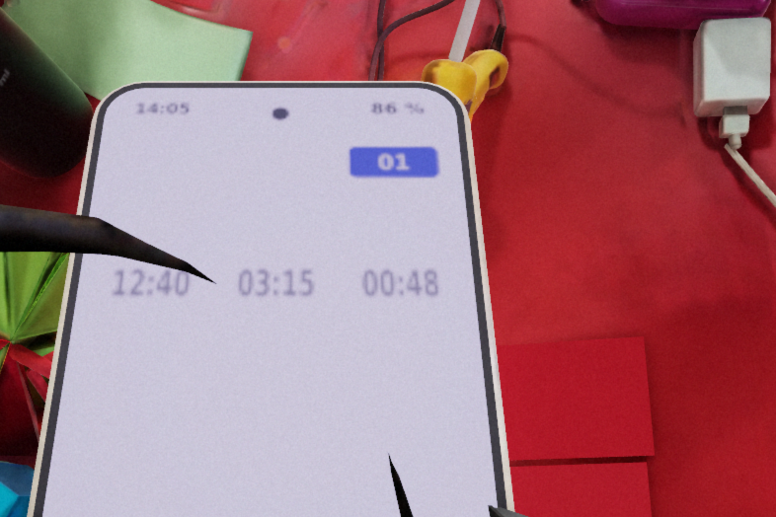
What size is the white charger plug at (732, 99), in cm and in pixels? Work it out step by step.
Physical size ≈ 8.2 cm
Opposite edges: (732, 18), (732, 149)
Apparent size = 149 − 18 = 131 px
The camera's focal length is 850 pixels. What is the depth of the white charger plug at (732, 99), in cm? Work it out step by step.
Distance from the camera = focal length × physical size ÷ apparent size = 850 × 8.2 ÷ 131 = 53.2 cm
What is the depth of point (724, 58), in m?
0.525
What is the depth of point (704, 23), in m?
0.531
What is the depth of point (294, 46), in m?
0.615
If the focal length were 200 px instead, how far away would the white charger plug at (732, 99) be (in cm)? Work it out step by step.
Distance from the camera = focal length × physical size ÷ apparent size = 200 × 8.2 ÷ 131 = 12.5 cm
